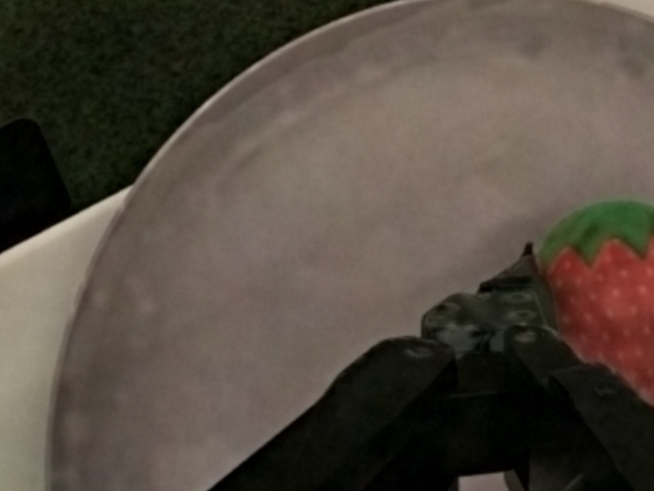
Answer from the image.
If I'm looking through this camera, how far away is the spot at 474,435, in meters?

around 0.106m

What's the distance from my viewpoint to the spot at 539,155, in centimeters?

around 21.3cm

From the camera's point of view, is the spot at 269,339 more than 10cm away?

yes

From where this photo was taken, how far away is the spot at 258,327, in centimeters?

around 22.9cm

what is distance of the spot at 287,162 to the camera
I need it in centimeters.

around 23.9cm

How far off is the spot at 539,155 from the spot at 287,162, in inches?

around 3.6in

